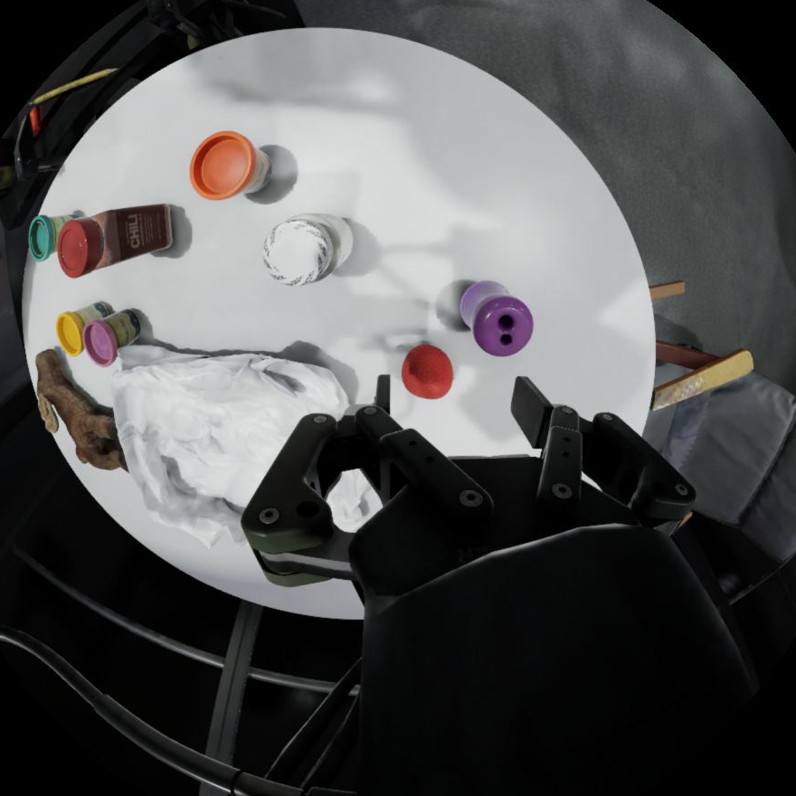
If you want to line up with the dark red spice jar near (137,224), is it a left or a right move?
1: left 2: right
1
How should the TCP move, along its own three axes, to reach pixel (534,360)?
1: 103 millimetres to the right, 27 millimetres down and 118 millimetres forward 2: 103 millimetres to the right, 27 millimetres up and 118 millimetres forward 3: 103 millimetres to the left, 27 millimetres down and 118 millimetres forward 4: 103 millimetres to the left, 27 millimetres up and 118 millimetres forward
1
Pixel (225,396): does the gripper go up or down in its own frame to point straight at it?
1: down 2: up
1
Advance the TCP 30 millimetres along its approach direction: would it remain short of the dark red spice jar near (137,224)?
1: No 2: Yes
2
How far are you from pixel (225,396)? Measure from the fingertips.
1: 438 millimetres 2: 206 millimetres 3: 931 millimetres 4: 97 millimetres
2
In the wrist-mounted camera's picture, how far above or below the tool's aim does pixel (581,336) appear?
Up: 1 millimetre.
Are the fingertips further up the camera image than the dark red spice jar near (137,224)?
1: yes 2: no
2
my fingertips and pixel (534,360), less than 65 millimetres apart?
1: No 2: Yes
1
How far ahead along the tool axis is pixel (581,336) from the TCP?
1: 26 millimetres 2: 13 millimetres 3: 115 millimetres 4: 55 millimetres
3
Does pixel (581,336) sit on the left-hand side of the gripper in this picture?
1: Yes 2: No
2
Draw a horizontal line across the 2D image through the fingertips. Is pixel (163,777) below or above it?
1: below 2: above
1
